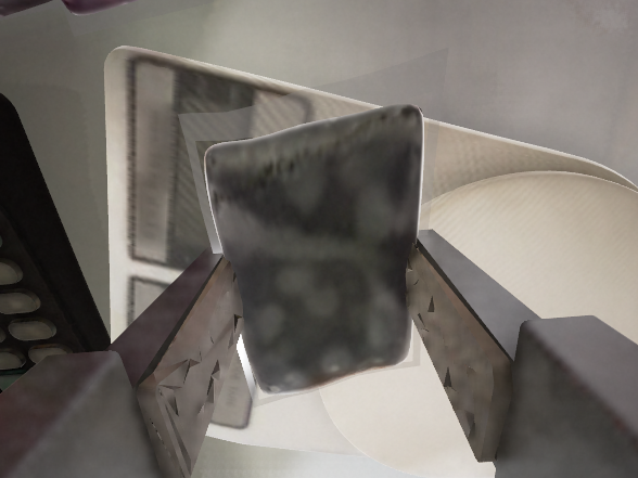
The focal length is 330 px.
Where along the depth axis is the spot at pixel column 222, row 258, counting from the camera?
A) 6.5 centimeters B) 4.1 centimeters
A)
Need to know if the black bead packet near column 330, row 191 is further from the camera than the spot at pixel column 489, row 463.
A) Yes B) No
B)
How far is the spot at pixel column 5, row 1 from where the picture was taken?
A) 21.8 centimeters B) 10.1 centimeters
B)
Quick one: the spot at pixel column 18, row 205 or the spot at pixel column 406, row 459, which is farther out from the camera?
A) the spot at pixel column 18, row 205 B) the spot at pixel column 406, row 459
B)
Work out how far the spot at pixel column 357, row 227 is from the camera's viewpoint.
A) 11.8 centimeters B) 3.0 centimeters C) 6.0 centimeters
C)
